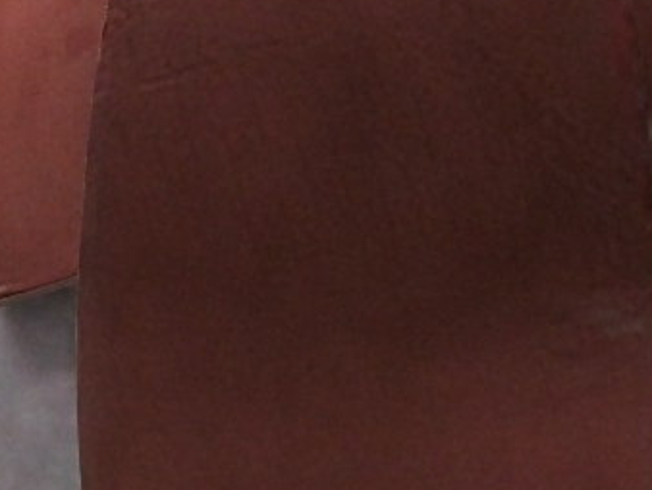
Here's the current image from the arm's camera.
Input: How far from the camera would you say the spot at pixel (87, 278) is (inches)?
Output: about 4.2 in
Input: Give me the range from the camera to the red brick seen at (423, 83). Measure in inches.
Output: about 4.3 in
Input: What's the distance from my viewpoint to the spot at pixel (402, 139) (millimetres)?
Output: about 108 mm
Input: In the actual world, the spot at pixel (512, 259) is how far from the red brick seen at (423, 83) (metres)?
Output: about 0.037 m
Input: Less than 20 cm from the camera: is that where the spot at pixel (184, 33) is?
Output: yes
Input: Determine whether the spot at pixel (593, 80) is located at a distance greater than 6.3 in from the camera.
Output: no
